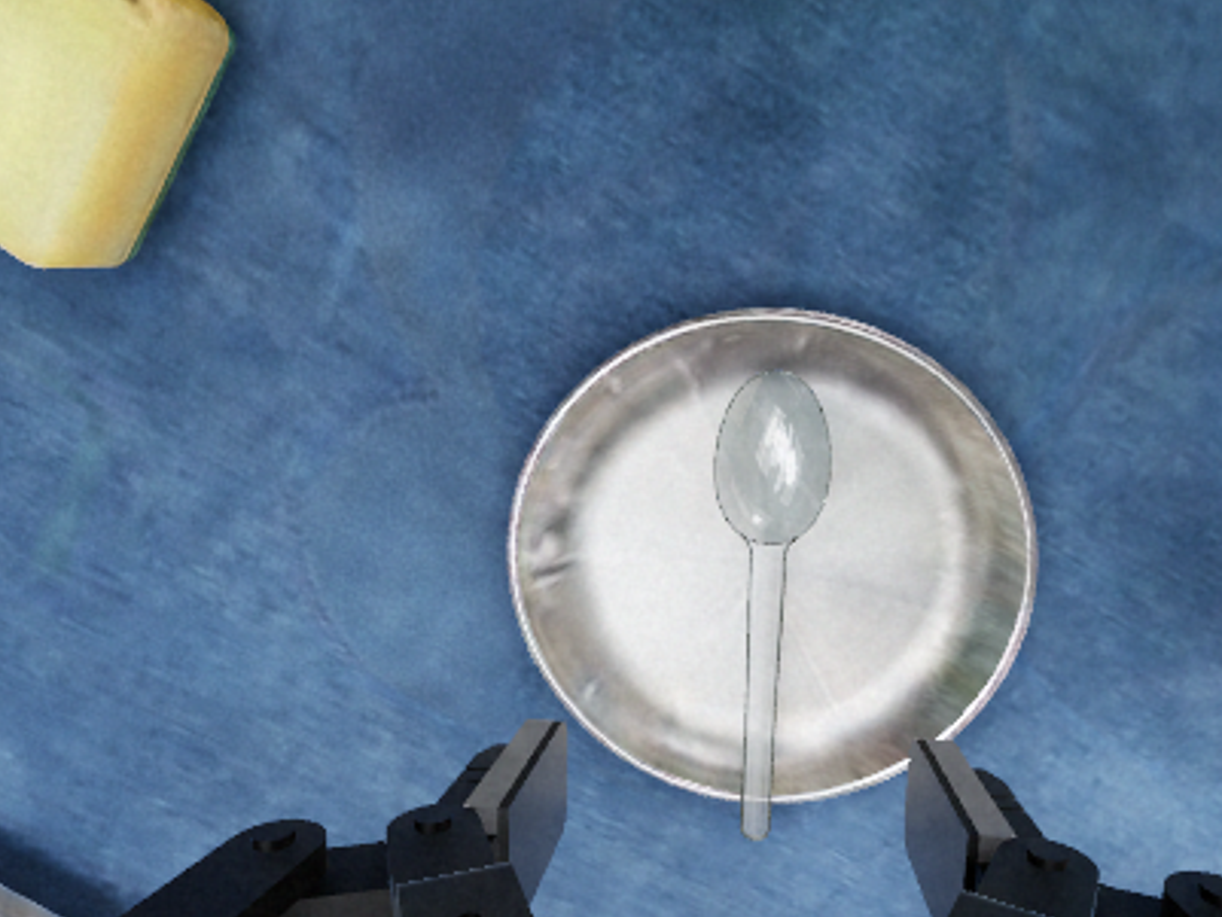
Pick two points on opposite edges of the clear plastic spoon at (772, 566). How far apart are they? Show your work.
Actual size ~ 11.5 cm
Opposite edges: (772, 369), (772, 782)
Size in pixels = 782 - 369 = 413 px
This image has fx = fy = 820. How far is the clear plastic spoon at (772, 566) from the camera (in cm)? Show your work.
Depth = focal length * actual size / size in pixels = 820 * 11.5 / 413 = 22.8 cm
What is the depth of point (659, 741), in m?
0.24
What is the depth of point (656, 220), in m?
0.20
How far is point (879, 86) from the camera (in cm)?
18.8
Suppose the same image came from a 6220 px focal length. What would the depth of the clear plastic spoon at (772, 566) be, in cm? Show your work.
Depth = focal length * actual size / size in pixels = 6220 * 11.5 / 413 = 173.2 cm
